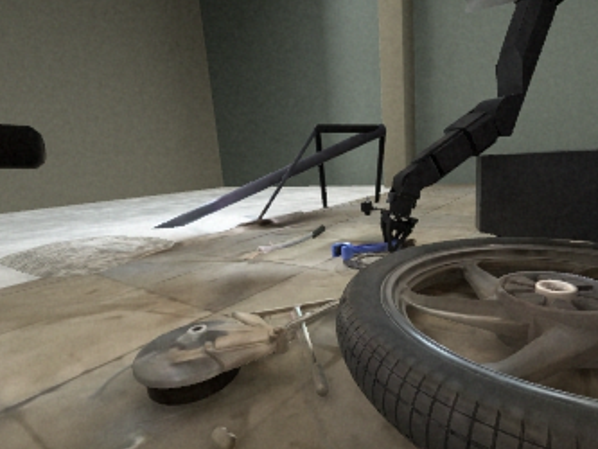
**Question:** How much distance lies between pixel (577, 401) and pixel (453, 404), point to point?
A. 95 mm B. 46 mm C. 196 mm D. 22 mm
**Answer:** A. 95 mm

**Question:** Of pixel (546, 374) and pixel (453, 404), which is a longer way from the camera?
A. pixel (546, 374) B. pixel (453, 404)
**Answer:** A. pixel (546, 374)

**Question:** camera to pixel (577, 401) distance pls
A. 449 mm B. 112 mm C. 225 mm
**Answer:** C. 225 mm

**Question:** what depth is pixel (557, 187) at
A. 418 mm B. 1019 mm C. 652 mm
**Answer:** C. 652 mm

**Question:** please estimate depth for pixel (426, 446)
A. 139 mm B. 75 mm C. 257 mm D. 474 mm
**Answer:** C. 257 mm

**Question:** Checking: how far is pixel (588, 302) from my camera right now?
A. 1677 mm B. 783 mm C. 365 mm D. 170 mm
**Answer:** C. 365 mm

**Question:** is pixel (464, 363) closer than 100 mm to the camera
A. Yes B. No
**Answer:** B. No

